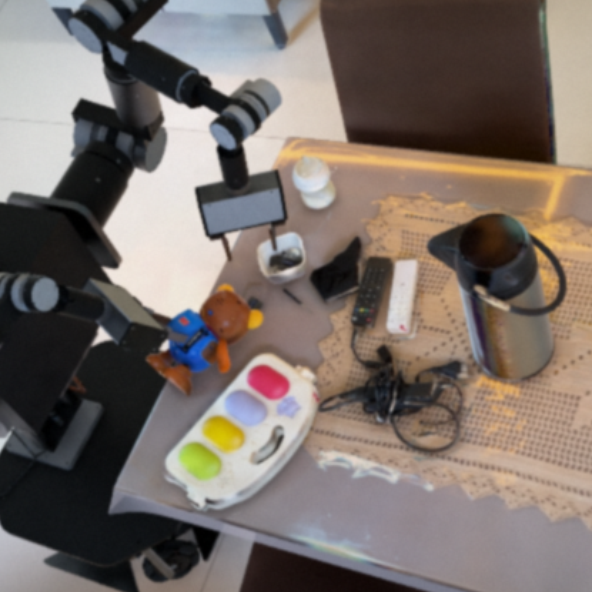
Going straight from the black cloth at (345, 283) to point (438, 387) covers 29 centimetres.
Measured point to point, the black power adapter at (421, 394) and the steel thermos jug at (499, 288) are 26 centimetres apart.
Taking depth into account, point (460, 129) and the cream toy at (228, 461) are 86 centimetres apart.
